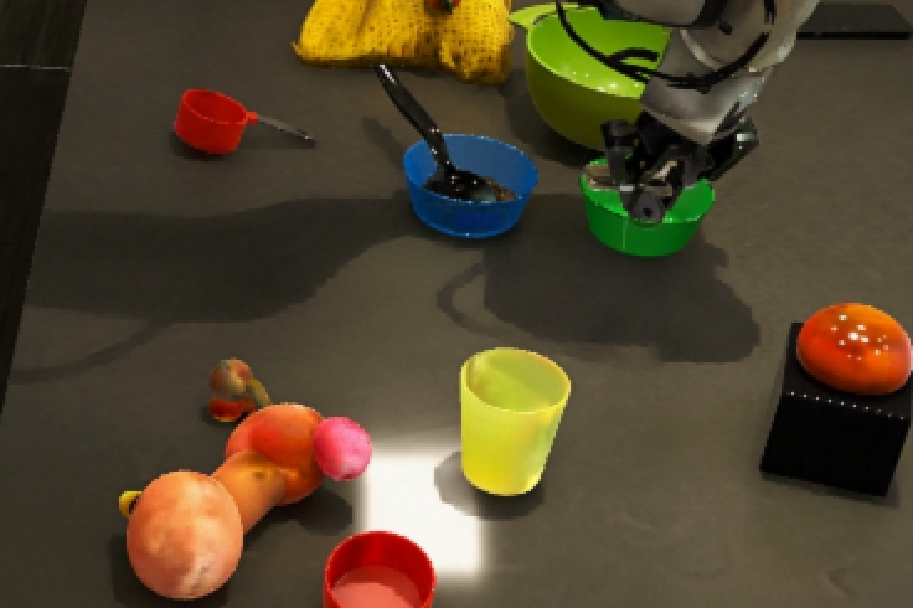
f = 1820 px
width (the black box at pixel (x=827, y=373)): 10 cm
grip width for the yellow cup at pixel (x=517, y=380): 7 cm
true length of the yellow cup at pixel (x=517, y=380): 10 cm
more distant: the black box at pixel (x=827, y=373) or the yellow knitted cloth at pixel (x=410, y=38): The yellow knitted cloth
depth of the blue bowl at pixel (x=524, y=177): 161 cm
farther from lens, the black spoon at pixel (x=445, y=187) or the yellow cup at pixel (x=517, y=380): The black spoon
